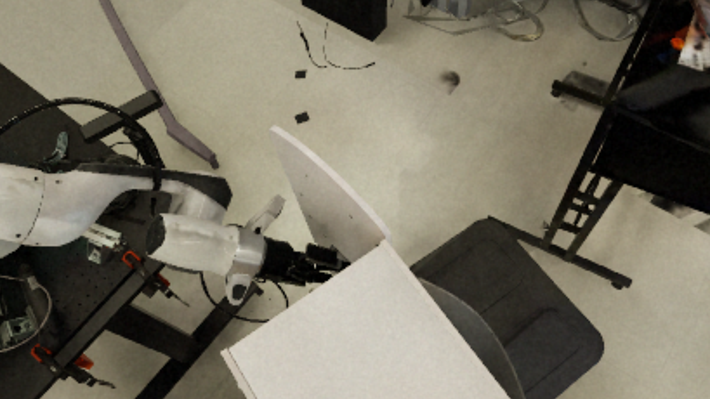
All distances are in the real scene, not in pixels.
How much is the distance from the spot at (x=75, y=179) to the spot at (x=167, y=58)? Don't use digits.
One hundred eighty-eight centimetres
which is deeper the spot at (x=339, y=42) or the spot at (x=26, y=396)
The spot at (x=339, y=42)
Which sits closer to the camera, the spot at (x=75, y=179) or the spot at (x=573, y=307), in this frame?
The spot at (x=75, y=179)
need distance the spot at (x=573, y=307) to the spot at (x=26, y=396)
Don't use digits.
One hundred forty-two centimetres
